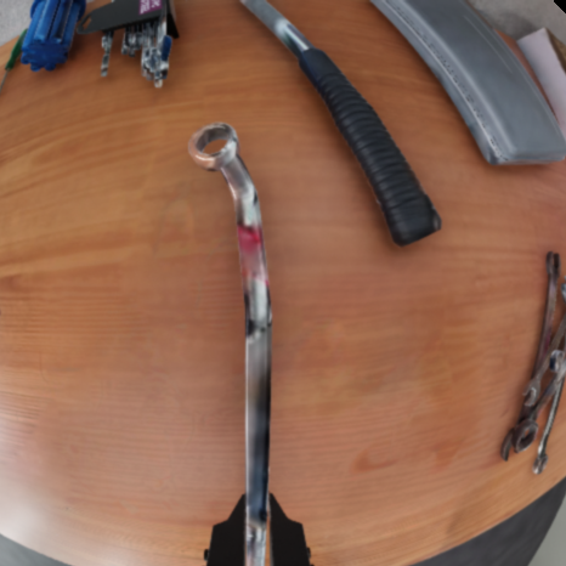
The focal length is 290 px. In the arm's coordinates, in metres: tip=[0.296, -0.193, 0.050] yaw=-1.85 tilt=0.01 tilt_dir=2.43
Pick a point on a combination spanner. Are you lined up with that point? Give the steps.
Combination spanner: at (552, 415)
Where the gripper would land: (256, 462)
Offset right in the image ≈ 0.280 m
Offset up in the image ≈ -0.012 m, after correcting for the viewing angle (in raw pixels, the point is above the landing spot)
Image right, in the arm's axes = (cos(yaw), sin(yaw)) = (cos(-1.85), sin(-1.85)) = (-0.276, -0.961)
Image up, in the arm's axes = (-sin(yaw), cos(yaw)) = (0.961, -0.276)
Move = offset right × image right + offset up × image up = 0.280 × (-0.276, -0.961) + (-0.012) × (0.961, -0.276) = (-0.089, -0.266) m
Target = tip + move = (0.296, -0.193) + (-0.089, -0.266) = (0.207, -0.459) m
Length of the move = √((-0.089)² + (-0.266)²) = 0.280 m
Lined up (within 0.02 m)? 0.280 ≥ 0.02, so no
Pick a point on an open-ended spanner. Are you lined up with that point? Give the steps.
Open-ended spanner: at (550, 262)
Where the gripper would land: (256, 462)
Offset right in the image ≈ 0.253 m
Offset up in the image ≈ 0.130 m
Image right, in the arm's axes = (cos(yaw), sin(yaw)) = (cos(-1.85), sin(-1.85)) = (-0.276, -0.961)
Image up, in the arm's axes = (-sin(yaw), cos(yaw)) = (0.961, -0.276)
Move = offset right × image right + offset up × image up = 0.253 × (-0.276, -0.961) + 0.130 × (0.961, -0.276) = (0.055, -0.279) m
Target = tip + move = (0.296, -0.193) + (0.055, -0.279) = (0.351, -0.472) m
Length of the move = √(0.055² + (-0.279)²) = 0.284 m
Lined up (within 0.02 m)? 0.284 ≥ 0.02, so no
